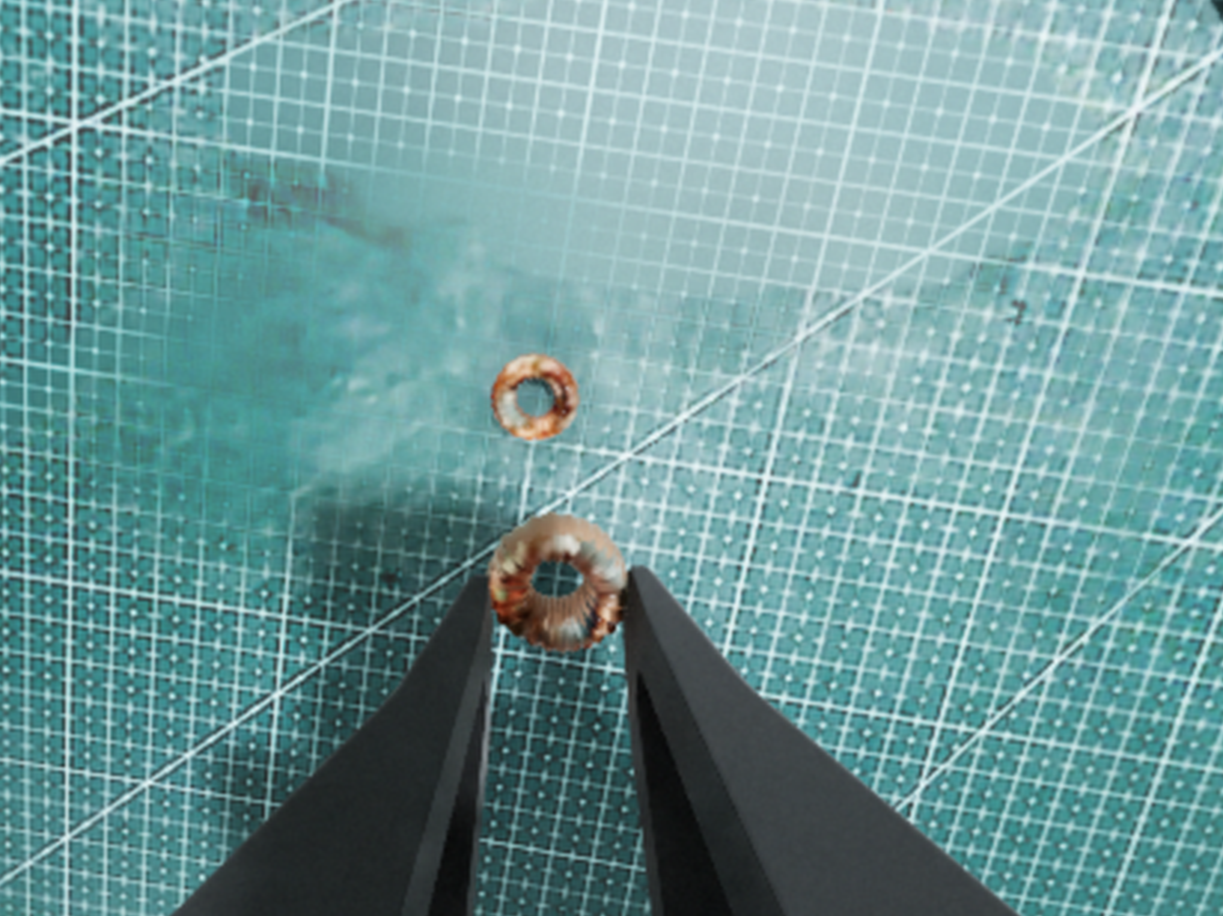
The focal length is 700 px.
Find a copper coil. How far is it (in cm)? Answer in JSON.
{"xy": [572, 614], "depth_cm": 10.6}
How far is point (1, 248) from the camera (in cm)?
14.4
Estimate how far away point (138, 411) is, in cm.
15.0
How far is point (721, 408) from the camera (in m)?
0.145
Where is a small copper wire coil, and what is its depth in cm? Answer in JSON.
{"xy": [516, 417], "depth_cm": 14.0}
